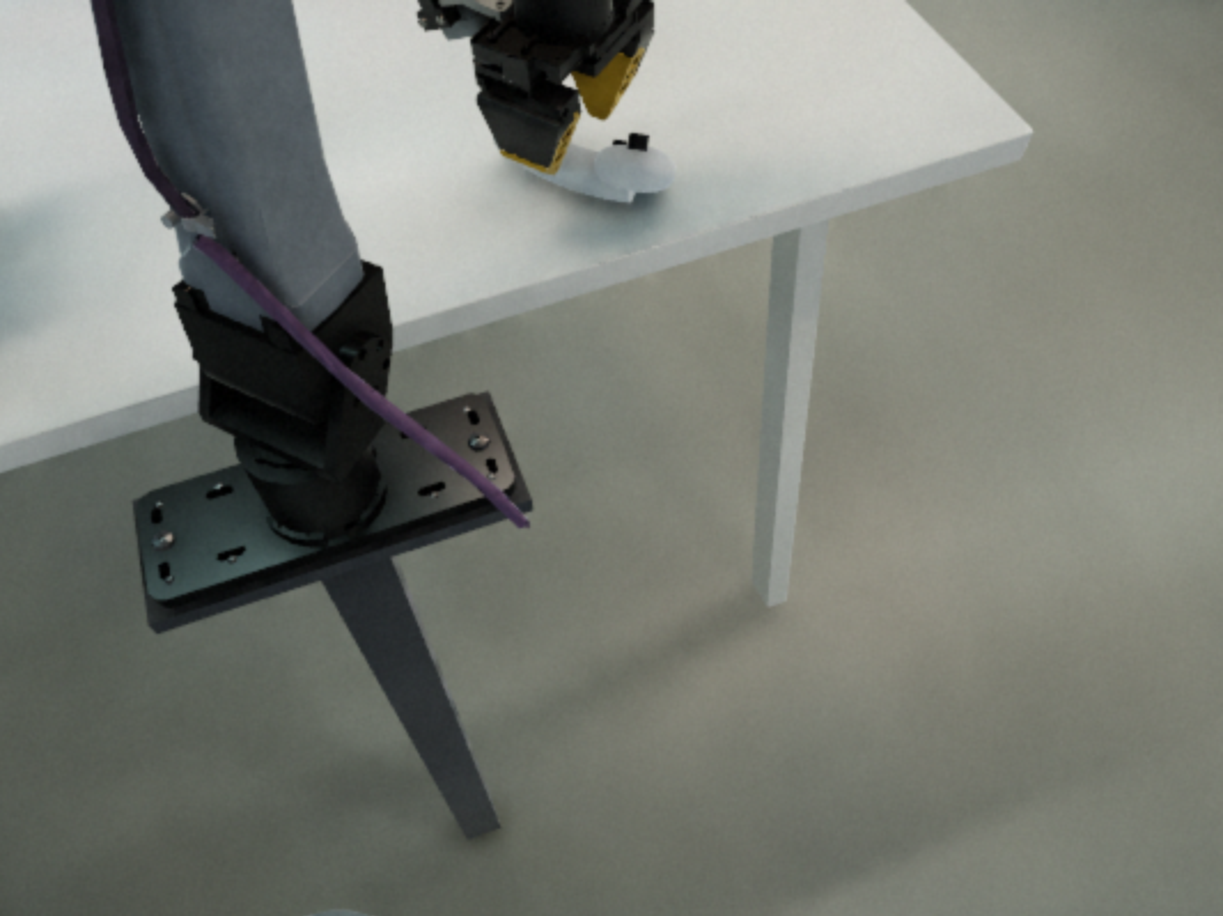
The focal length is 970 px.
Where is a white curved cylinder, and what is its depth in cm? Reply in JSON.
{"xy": [643, 166], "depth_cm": 61.9}
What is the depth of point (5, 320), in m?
0.63
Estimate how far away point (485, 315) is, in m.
0.64
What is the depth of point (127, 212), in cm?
68.3
